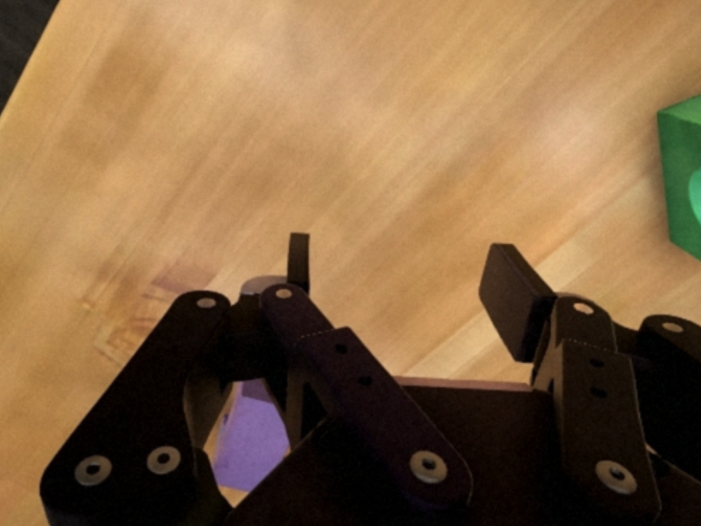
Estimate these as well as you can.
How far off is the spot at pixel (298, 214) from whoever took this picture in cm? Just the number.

23.9

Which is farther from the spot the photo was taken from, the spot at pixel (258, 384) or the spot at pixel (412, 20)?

spot at pixel (258, 384)

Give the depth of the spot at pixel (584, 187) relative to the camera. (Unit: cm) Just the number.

24.7

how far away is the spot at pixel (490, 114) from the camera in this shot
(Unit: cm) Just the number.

22.4

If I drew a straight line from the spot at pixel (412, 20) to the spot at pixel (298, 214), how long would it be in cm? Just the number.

10.4

